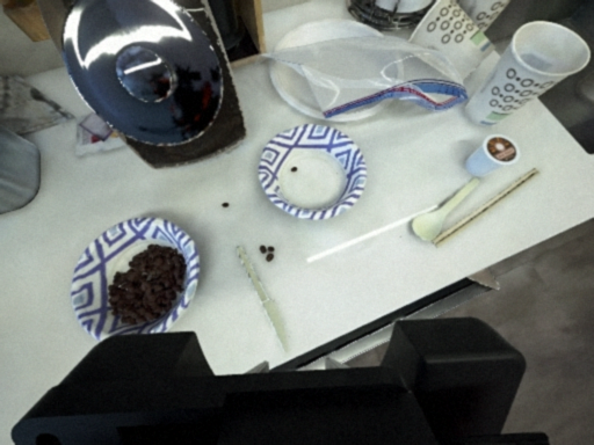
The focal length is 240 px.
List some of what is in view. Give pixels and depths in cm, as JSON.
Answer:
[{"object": "paper packets", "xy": [82, 141], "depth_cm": 37.6}, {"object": "nearly empty bowl", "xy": [331, 152], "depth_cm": 36.8}, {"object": "clear zip bag", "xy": [348, 74], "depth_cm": 32.8}, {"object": "paper cup", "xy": [536, 61], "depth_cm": 34.4}]

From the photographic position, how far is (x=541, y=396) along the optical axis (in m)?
1.019

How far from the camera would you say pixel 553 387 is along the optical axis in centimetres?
103.0

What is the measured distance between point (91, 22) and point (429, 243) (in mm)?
431

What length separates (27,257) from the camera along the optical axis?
32.3cm

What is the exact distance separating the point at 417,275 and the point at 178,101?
0.353m

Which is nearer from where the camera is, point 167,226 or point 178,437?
point 178,437

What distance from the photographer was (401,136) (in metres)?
0.391

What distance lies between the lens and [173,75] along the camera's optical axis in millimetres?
224

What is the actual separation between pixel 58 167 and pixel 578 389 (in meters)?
1.911

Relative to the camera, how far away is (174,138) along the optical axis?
25.3cm

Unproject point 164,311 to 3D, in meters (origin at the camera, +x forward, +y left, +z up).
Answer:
(0.293, 0.165, -0.110)

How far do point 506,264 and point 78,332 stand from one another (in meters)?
1.606

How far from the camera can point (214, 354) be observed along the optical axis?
0.952 feet

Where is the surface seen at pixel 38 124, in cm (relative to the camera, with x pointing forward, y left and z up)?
(38.6, 42.2, 16.0)

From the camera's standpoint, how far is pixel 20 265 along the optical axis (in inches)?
12.57

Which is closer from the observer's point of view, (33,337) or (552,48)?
(33,337)

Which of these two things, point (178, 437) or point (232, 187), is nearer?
point (178, 437)
